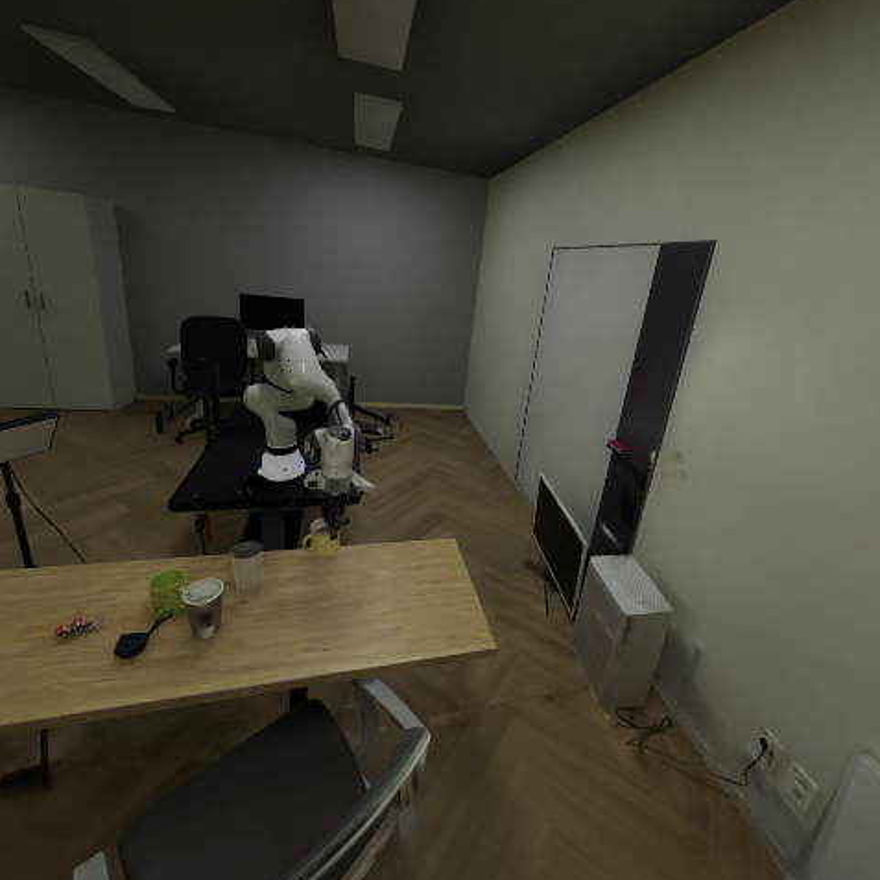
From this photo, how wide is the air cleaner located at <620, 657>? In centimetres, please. 42 cm
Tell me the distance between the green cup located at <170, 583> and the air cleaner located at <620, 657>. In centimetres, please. 162 cm
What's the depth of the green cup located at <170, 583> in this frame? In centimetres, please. 122 cm
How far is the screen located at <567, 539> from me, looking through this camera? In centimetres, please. 218 cm
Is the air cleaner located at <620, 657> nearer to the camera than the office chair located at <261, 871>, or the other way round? the office chair
